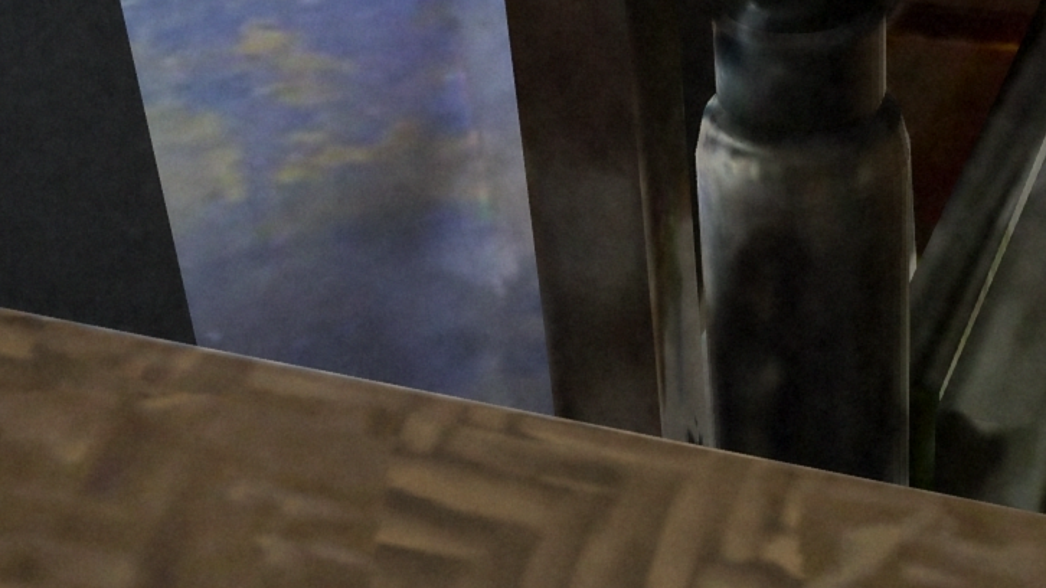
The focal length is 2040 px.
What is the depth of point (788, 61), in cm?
64.1
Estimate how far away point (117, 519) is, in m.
0.345
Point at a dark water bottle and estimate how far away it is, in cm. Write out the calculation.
Pixel: (840, 241)
Opposite edges: (703, 286), (909, 286)
Apparent span = 909 - 703 = 206 px
Physical span: about 7.0 cm
Distance = focal length * physical span / apparent span = 2040 * 7.0 / 206 = 69.3 cm
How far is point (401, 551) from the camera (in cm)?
33.9
